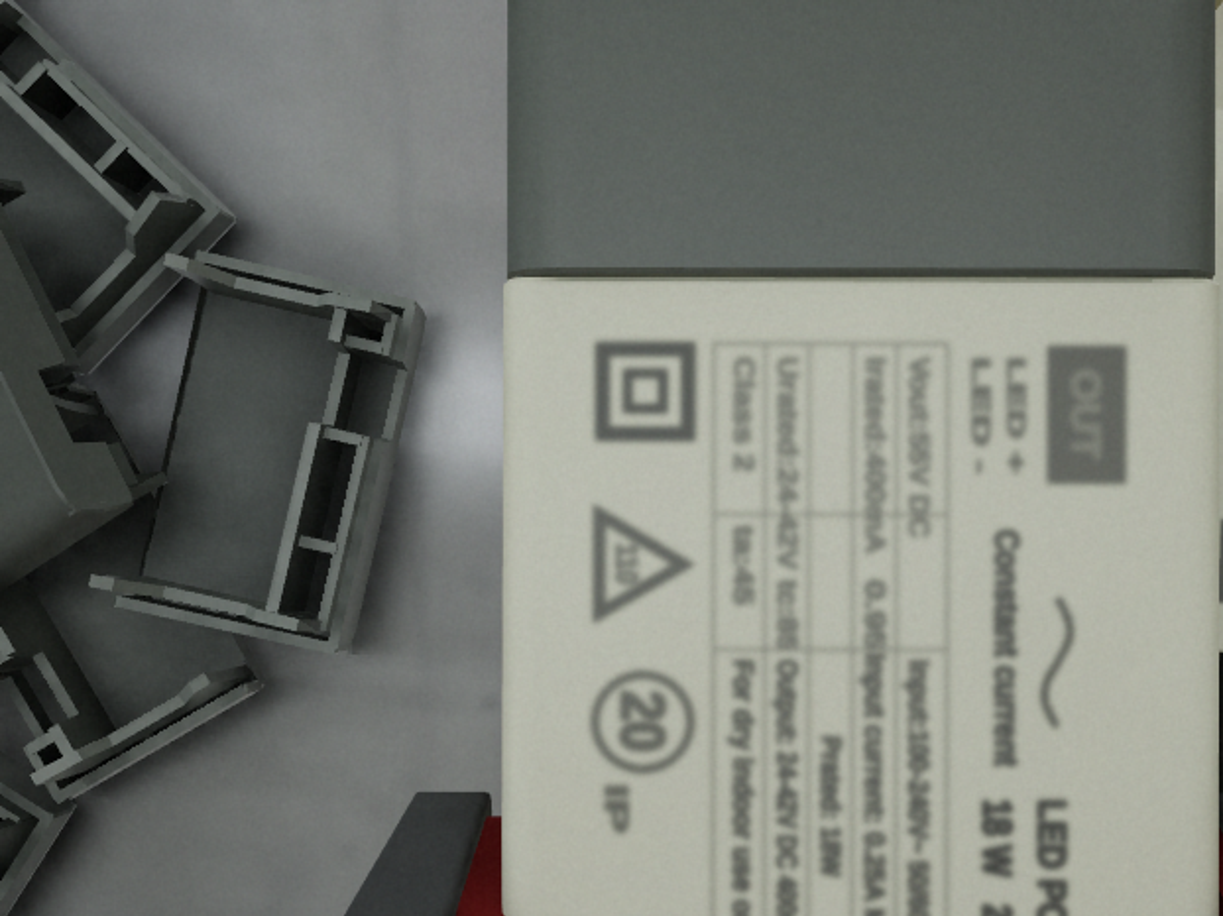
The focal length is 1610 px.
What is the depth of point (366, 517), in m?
0.18
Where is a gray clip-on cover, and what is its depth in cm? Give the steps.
Pixel: (293, 382)
Edges: (217, 628), (299, 273)
Size in pixels = √((299 - 217)² + (628 - 273)²) = 364 px
Real size ≈ 4.0 cm
Distance = focal length × real size / size in pixels = 1610 × 4.0 / 364 = 17.7 cm
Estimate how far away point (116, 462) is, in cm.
16.5
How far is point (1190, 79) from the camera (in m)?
0.09
